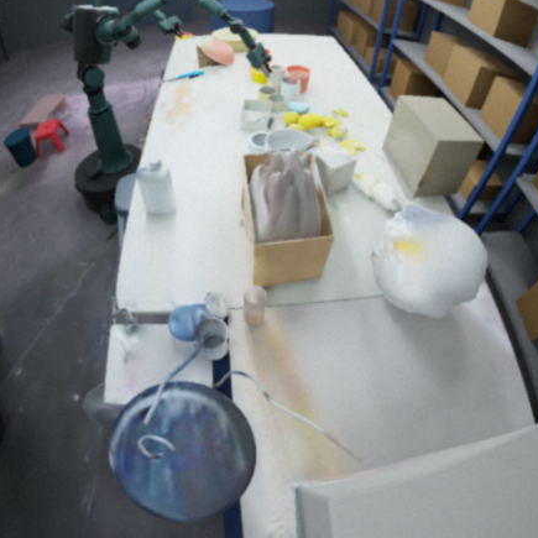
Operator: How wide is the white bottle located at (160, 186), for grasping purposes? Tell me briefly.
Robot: About 10.7cm across.
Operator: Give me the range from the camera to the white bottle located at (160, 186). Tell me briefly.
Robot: Around 103.5cm.
